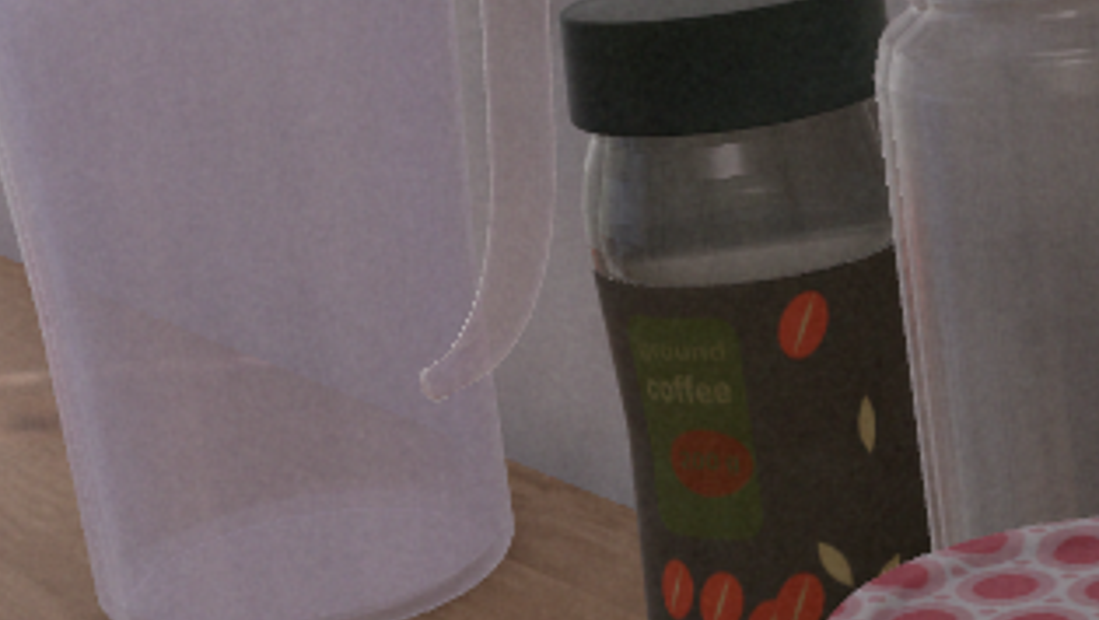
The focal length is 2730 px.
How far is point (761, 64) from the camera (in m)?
0.515
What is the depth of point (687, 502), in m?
0.546
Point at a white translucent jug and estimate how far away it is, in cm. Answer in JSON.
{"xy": [253, 502], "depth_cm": 67.1}
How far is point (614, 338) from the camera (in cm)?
55.2
